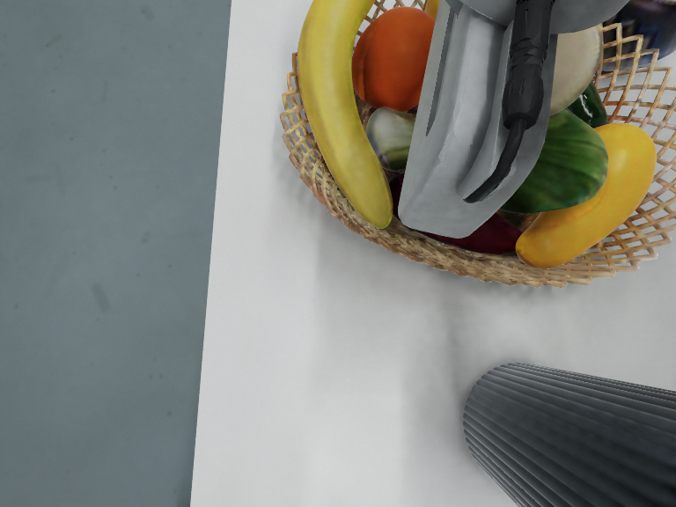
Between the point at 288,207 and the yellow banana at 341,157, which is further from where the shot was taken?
The point at 288,207
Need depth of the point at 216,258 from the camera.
13.1 in
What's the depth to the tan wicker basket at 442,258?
11.7 in
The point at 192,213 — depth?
44.2 in
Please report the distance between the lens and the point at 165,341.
41.5 in
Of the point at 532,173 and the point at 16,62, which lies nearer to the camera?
The point at 532,173
